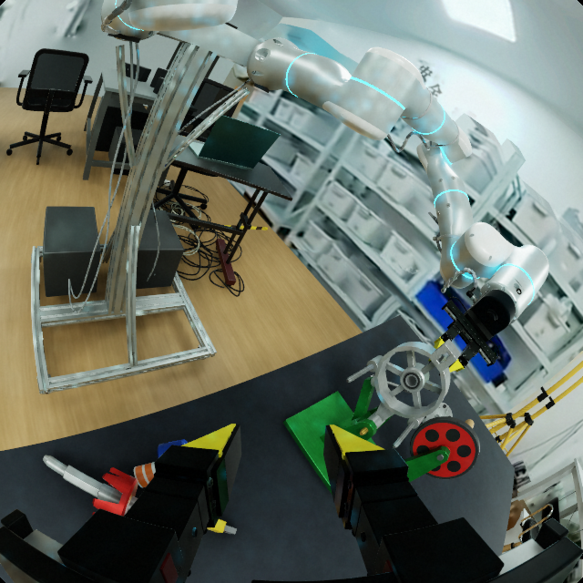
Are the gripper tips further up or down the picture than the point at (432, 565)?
up
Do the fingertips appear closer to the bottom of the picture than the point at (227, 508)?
no
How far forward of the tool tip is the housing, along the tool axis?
approx. 0.19 m
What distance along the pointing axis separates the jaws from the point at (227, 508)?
approx. 0.13 m
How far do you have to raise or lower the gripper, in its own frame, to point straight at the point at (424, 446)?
down by 0.15 m
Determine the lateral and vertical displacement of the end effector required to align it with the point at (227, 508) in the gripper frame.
left by 0.07 m and down by 0.17 m
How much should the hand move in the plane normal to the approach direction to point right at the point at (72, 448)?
left by 0.23 m and down by 0.09 m
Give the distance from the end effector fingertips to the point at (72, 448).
approx. 0.26 m
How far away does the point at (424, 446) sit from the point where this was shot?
approx. 0.34 m
